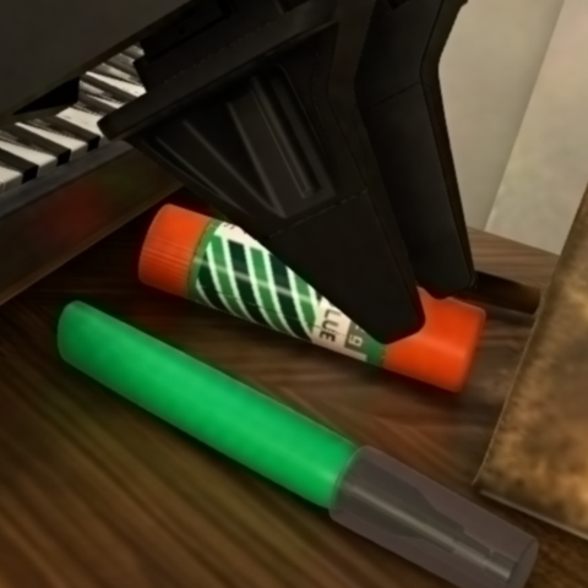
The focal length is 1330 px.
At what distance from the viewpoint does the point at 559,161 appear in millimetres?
2074

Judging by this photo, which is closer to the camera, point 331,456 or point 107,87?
point 331,456

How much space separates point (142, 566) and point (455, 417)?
0.446ft

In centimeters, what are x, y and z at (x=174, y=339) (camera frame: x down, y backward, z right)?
(1.3, -37.7, -3.4)

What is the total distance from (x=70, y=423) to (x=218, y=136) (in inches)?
3.21

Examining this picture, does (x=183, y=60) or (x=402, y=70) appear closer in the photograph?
(x=183, y=60)

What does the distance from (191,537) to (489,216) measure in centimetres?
189.4

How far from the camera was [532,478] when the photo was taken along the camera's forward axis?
1.101 ft

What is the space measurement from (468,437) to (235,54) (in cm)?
15.5

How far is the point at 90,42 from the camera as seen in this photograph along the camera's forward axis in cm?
22.5

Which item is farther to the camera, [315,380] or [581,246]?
[315,380]

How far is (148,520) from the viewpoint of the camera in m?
0.29

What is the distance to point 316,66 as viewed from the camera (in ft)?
0.87

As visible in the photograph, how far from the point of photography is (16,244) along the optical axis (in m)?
0.33

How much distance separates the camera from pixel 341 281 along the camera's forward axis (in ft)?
0.95

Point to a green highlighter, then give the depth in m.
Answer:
(289,462), 0.305 m

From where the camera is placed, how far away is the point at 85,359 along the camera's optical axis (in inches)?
13.11

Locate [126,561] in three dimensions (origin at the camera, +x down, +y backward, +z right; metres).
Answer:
(0.054, -0.270, -0.034)
